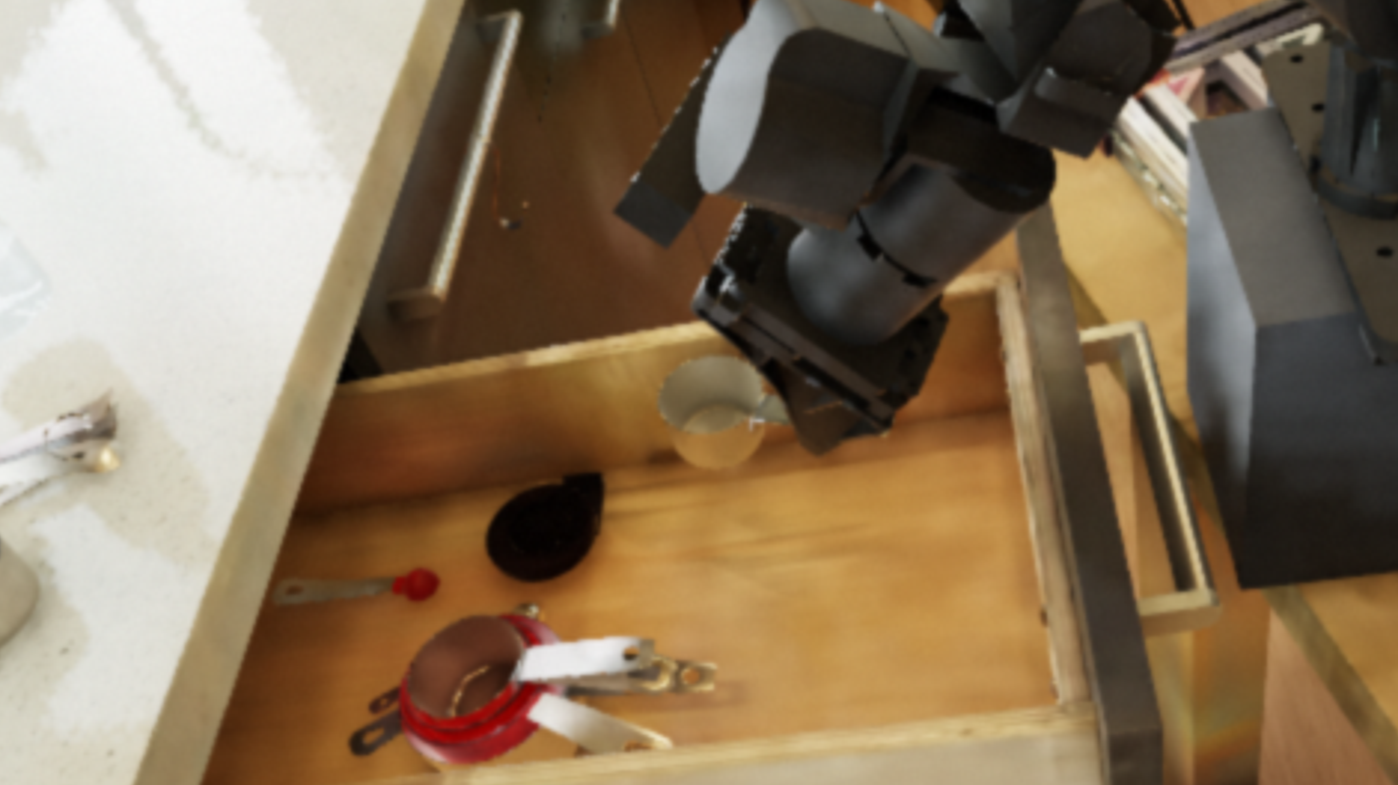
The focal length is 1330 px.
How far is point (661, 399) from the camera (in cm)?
66.9
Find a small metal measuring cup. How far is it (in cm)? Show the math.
Location: (715, 411)
Edges: (696, 359), (744, 457)
Size in pixels = sqrt((744 - 696)^2 + (457 - 359)^2) = 109 px
Physical size: about 5.8 cm
Depth = focal length * physical size / size in pixels = 1330 * 5.8 / 109 = 70.8 cm
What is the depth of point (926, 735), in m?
0.500
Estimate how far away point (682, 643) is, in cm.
66.6
